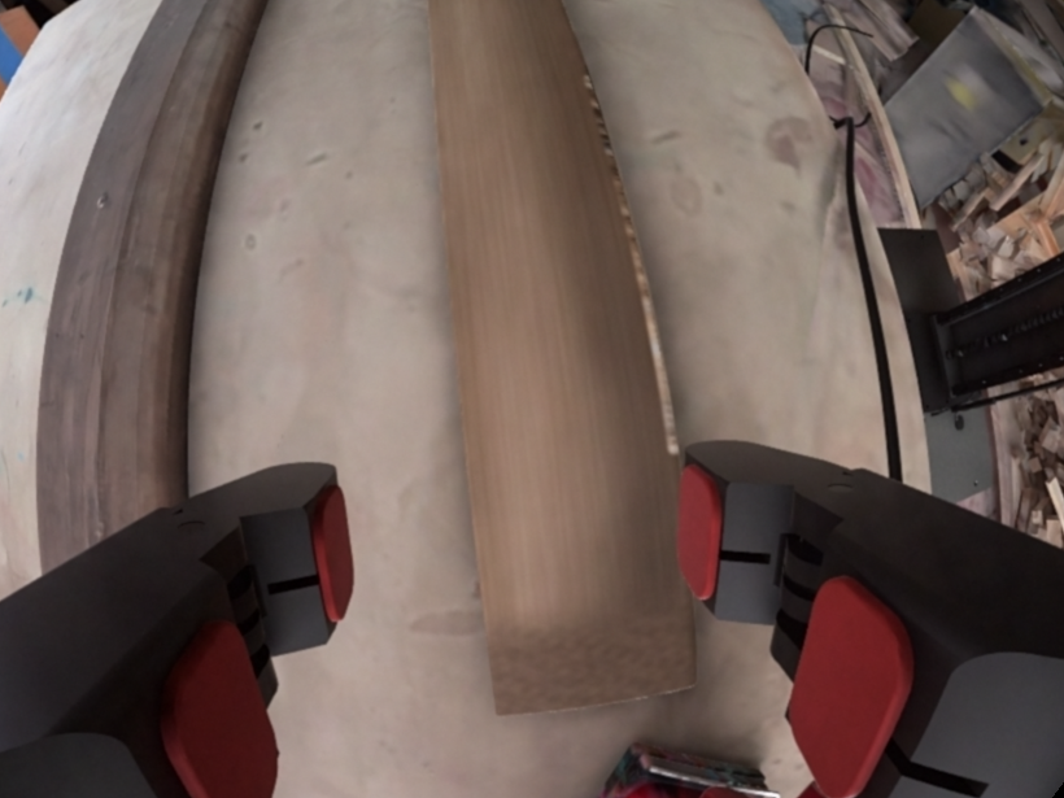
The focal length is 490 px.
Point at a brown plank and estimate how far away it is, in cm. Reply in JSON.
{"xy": [507, 51], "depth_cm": 26.1}
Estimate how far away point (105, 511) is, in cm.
19.6
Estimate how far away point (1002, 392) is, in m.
0.80
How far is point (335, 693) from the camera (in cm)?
21.4
